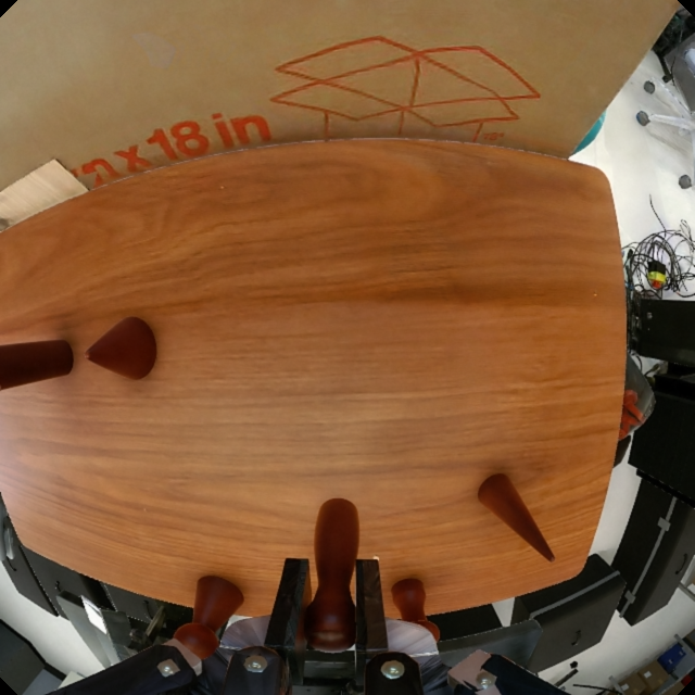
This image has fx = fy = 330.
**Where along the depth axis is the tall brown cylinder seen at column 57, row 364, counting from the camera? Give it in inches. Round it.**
The camera sees the tall brown cylinder seen at column 57, row 364 at a depth of 6 inches.

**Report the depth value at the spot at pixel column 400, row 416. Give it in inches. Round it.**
The distance from the camera to the spot at pixel column 400, row 416 is 7 inches.

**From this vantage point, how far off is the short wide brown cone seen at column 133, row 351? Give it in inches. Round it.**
The estimated depth of the short wide brown cone seen at column 133, row 351 from the camera is 6 inches.

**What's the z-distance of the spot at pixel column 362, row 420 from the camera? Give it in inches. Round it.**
From the lens, the spot at pixel column 362, row 420 is about 7 inches away.

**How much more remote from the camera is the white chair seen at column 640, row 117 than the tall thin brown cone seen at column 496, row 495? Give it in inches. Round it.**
Subtracting the depth of the tall thin brown cone seen at column 496, row 495 from that of the white chair seen at column 640, row 117 gives 25 inches.

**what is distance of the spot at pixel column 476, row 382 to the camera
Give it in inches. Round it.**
The distance between the lens and the spot at pixel column 476, row 382 is 7 inches.

